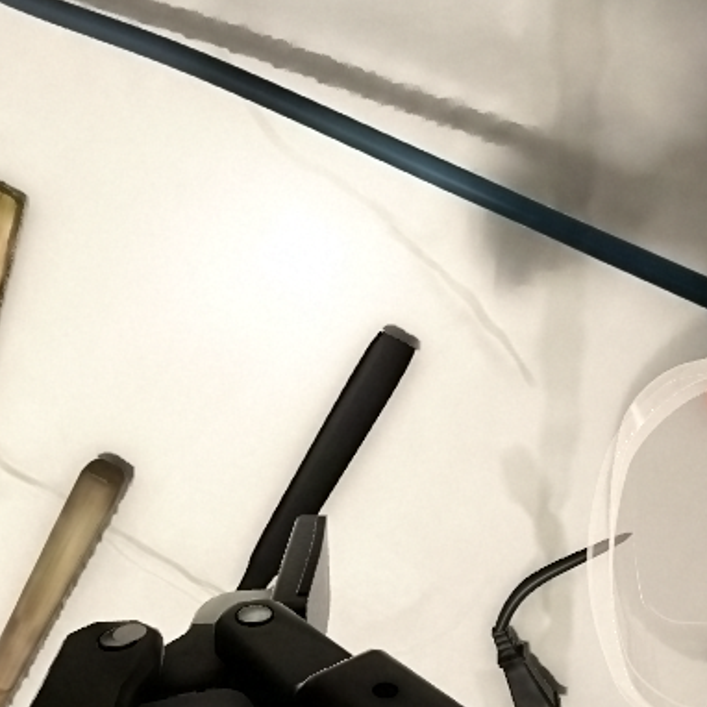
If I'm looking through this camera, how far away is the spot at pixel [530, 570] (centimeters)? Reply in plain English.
Looking through the camera, the spot at pixel [530, 570] is about 33.1 cm away.
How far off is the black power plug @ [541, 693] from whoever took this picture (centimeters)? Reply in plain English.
The distance between the lens and the black power plug @ [541, 693] is 33.4 cm.
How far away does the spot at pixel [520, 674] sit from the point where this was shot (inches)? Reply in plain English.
The range from the camera to the spot at pixel [520, 674] is 13.2 in.
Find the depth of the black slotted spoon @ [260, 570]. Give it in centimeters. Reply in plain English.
From where the picture was taken, the black slotted spoon @ [260, 570] is about 34.2 cm away.
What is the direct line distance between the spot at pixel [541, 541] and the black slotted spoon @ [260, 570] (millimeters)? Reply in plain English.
From the spot at pixel [541, 541] to the black slotted spoon @ [260, 570] it is 128 mm.
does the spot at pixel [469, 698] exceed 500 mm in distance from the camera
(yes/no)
no
